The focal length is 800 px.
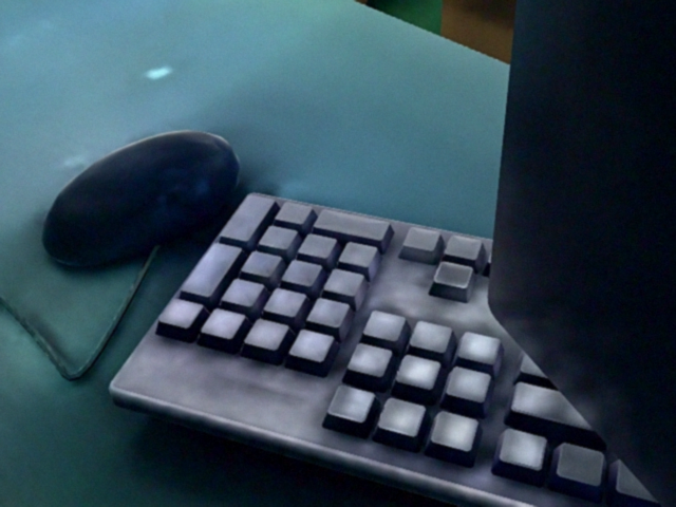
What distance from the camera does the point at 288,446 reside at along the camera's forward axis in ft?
0.956

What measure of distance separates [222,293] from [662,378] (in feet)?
0.669

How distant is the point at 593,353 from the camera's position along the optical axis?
0.212 metres

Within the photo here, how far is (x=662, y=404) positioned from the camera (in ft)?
0.625

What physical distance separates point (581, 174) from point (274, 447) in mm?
160

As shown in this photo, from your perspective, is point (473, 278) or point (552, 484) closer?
point (552, 484)

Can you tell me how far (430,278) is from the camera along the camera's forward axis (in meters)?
0.354

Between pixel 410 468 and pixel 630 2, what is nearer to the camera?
pixel 630 2

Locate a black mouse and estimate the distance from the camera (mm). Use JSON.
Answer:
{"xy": [142, 211], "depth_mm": 390}

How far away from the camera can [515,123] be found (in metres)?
0.221

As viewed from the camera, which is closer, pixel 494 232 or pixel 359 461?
pixel 494 232

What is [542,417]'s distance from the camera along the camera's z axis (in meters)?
0.287

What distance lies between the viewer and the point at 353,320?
1.099 ft

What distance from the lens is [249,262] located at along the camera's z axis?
0.354m

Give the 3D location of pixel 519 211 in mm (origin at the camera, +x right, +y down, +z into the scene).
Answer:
(52, -12, 232)

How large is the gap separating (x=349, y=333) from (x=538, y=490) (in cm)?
9.8

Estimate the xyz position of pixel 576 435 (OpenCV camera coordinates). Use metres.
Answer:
(0.084, 0.065, 0.285)
